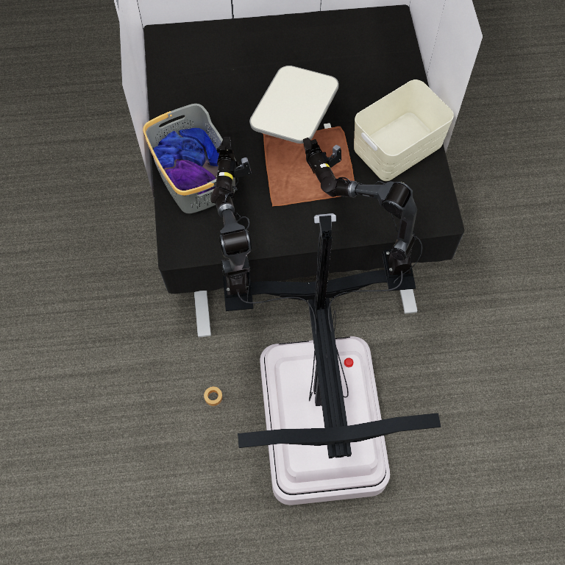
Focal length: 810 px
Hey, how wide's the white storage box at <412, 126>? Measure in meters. 0.39
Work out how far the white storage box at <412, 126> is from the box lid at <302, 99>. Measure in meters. 0.56
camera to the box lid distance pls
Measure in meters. 3.07
